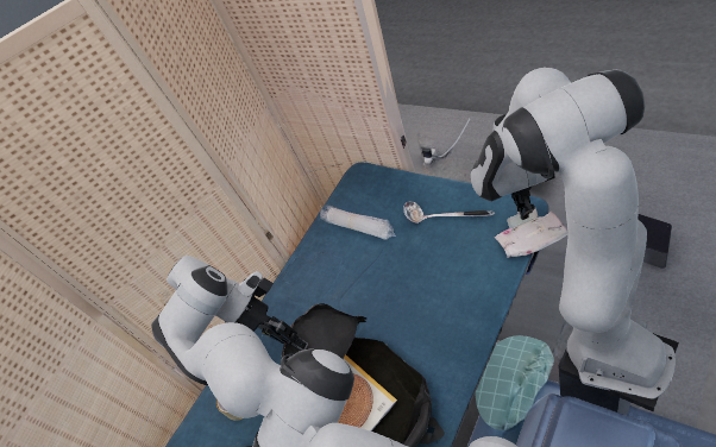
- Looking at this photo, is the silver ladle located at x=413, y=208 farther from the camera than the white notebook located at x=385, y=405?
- yes
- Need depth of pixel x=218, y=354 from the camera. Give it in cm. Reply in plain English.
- Roughly 90 cm from the viewpoint.
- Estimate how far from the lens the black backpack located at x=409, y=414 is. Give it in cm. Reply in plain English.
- Approximately 133 cm.
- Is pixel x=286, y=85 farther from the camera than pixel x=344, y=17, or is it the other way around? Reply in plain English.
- Pixel x=286, y=85 lies farther out.
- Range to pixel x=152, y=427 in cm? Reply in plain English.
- About 169 cm.
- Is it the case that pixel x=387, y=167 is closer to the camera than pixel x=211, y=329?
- no
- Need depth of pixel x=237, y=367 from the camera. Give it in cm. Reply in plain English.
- It's about 86 cm away.
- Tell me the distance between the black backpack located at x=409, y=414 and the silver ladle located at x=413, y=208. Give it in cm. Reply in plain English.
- Looks like 65 cm.
